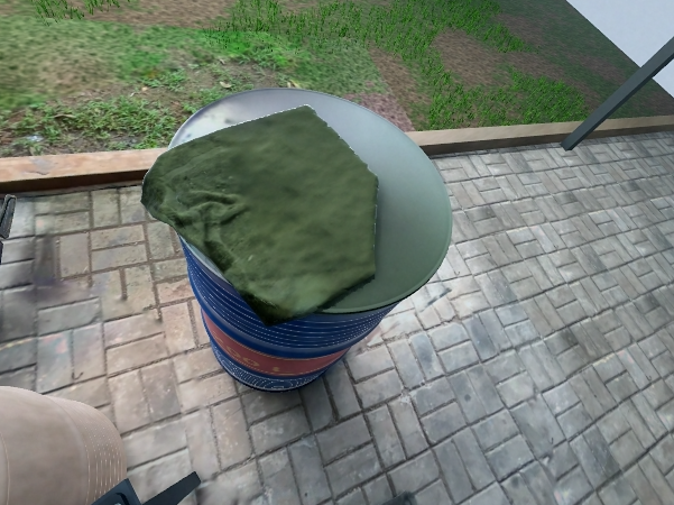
Operator: Which one is more distant from the lens: the green cloth at x=313, y=235 or point x=196, y=502?
Robot: The more distant is point x=196, y=502.
Operator: For this image, determine the depth of point x=334, y=165. Measure in centimeters.
Robot: The camera is 60.2 centimeters from point x=334, y=165.
Operator: What's the depth to point x=22, y=147 (centimeters)?
Robot: 146.2 centimeters, roughly.
Operator: Along the viewing direction, how far away is point x=277, y=391 (centimeters)?
Robot: Around 118.0 centimeters.
Operator: Point x=353, y=227 or point x=473, y=393: which one is farther away from the camera?
Robot: Point x=473, y=393 is further.
Operator: Point x=7, y=140 is how far from the camera (centimeters)?
Robot: I'd say 145.9 centimeters.
